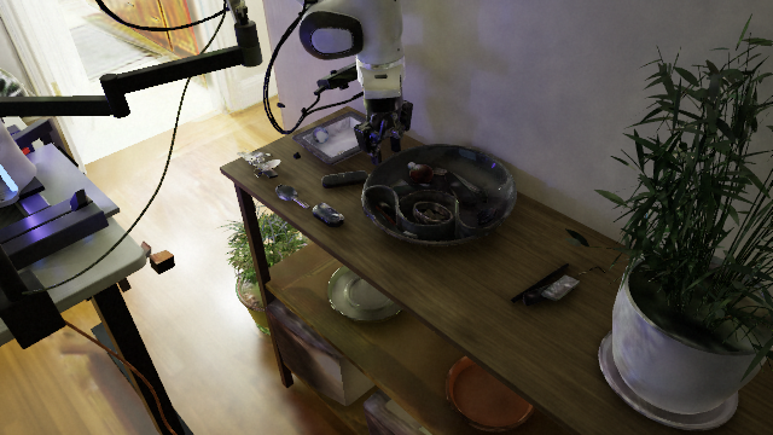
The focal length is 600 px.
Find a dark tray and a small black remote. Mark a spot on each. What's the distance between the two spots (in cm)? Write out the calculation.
Dark tray: at (455, 160), depth ≈ 117.5 cm
Small black remote: at (355, 177), depth ≈ 117.1 cm
Gap in the image plane ≈ 20.0 cm
Depth gap = 117.5 − 117.1 = 0.4 cm
Straight-line distance = √(gap in the image plane² + depth gap²) = √(20.0² + 0.4²) = 20.0 cm
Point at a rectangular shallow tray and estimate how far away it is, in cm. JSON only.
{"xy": [347, 141], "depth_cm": 129.0}
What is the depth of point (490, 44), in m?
1.023
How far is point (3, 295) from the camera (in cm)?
90.8
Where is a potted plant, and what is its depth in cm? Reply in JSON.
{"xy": [720, 331], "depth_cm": 66.8}
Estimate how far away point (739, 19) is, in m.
0.725
